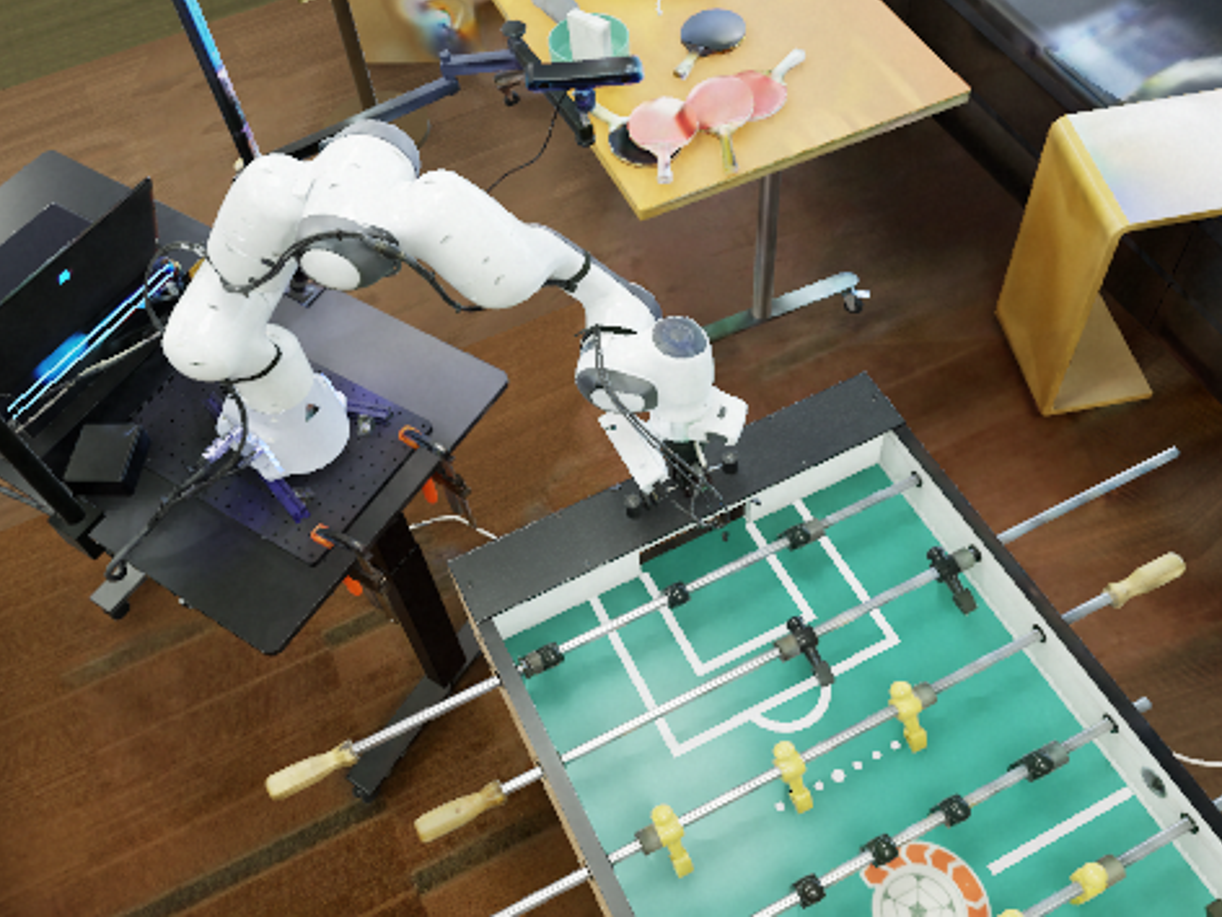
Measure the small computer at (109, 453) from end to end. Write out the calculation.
Actual size ≈ 12.0 cm
Edge pixels: (95, 497), (118, 425)
Apparent size = √((118 - 95)² + (497 - 425)²) = 76 px
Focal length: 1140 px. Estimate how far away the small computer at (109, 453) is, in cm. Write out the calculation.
Depth = focal length · actual size / apparent size = 1140 · 12.0 / 76 = 180.0 cm
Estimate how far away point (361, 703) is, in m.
2.495
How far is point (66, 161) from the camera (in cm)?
233.0
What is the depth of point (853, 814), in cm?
156.3
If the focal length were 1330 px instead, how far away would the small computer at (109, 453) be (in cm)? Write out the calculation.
Depth = focal length · actual size / apparent size = 1330 · 12.0 / 76 = 210.0 cm
